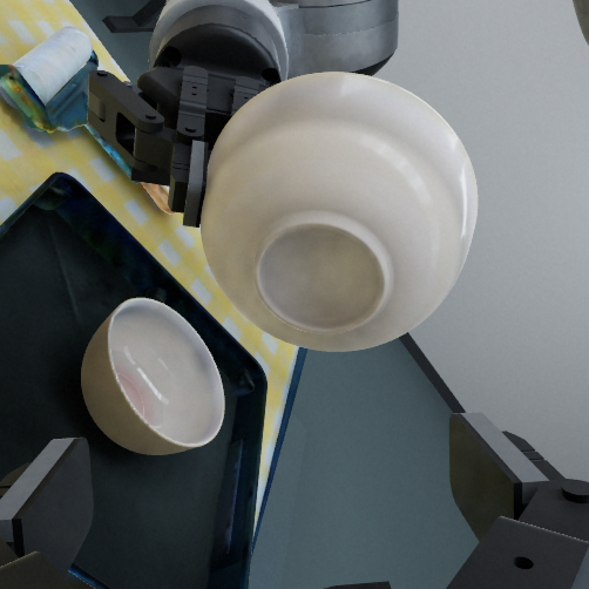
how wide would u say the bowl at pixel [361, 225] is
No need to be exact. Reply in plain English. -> The bowl at pixel [361, 225]: about 0.10 m.
